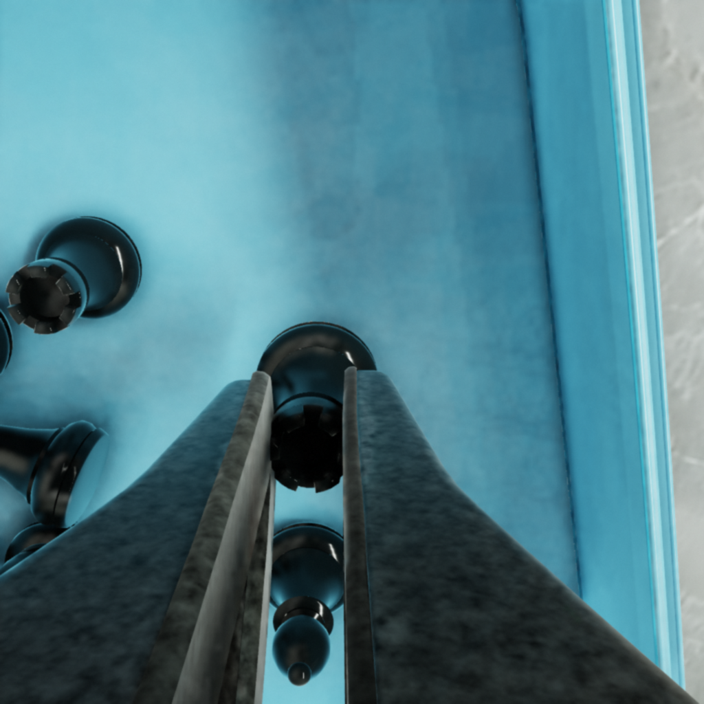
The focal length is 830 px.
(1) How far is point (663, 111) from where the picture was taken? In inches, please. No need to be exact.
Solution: 6 inches
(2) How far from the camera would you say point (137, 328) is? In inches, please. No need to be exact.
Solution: 6 inches
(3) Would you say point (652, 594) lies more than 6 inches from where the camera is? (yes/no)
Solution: no
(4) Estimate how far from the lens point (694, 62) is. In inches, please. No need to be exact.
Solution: 6 inches
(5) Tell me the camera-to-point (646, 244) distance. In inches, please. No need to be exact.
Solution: 4 inches
